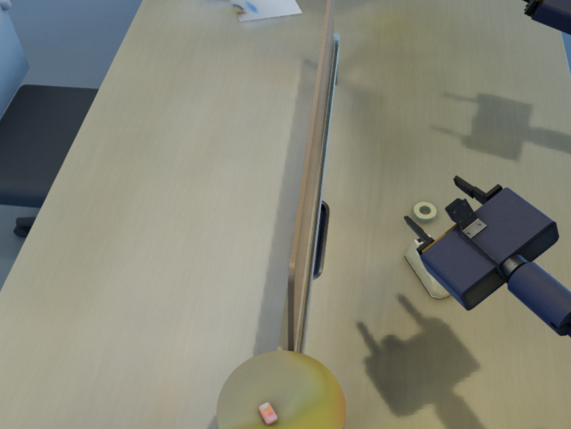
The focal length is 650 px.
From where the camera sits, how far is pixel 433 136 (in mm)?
1517

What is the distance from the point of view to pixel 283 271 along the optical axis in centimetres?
128.5

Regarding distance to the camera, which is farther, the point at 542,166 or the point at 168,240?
the point at 542,166

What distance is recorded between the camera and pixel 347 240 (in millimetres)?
1329

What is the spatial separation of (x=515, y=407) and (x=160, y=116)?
1016 millimetres

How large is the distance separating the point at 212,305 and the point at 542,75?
1.02 metres

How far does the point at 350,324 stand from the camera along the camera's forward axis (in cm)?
120.5

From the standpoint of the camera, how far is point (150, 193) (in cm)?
142.7

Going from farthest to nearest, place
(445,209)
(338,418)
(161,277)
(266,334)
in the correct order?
(161,277)
(266,334)
(338,418)
(445,209)

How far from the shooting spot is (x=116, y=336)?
3.936 ft

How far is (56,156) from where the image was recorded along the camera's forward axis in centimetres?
184.2

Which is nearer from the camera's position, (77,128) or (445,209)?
(445,209)

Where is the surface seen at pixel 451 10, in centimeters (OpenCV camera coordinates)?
(46.2, -56.5, 183.6)

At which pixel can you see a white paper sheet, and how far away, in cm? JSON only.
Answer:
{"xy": [268, 2], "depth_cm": 188.5}

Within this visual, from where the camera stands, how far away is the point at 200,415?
109.8 centimetres

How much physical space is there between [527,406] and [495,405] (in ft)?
0.17

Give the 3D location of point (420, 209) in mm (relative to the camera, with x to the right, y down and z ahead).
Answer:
(282, -10, 1373)

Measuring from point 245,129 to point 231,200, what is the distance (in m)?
0.22
